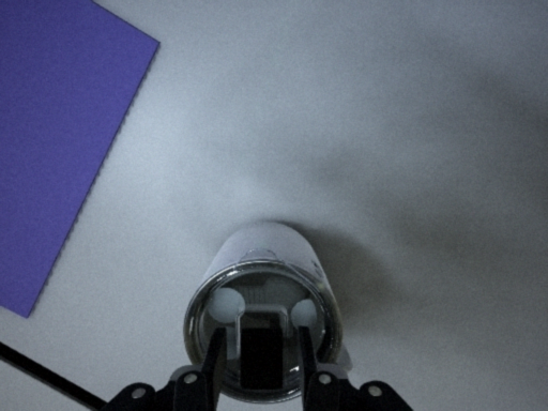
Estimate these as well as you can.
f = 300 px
What's the distance from my viewpoint to point <273, 381>?
(A) 10.7 cm
(B) 17.4 cm
B
Which is further into the scene, point <474, 160> or the white mug at pixel <244, 238>?
(A) point <474, 160>
(B) the white mug at pixel <244, 238>
A
Which is nearer to the camera, would you say: point <50, 52> or point <379, 334>?
(A) point <379, 334>
(B) point <50, 52>
B
Range to point <59, 404>?
(A) 6.2 cm
(B) 13.3 cm
(C) 28.5 cm
(D) 2.9 cm
C
Quick one: depth of point <490, 273>?
(A) 57.1 cm
(B) 26.1 cm
B
Quick one: depth of point <471, 351>?
(A) 47.6 cm
(B) 15.8 cm
(C) 27.4 cm
C
Find the real distance, not the image one, between the white mug at pixel <244, 238> and point <273, 381>.
(A) 18.9 cm
(B) 8.7 cm
B
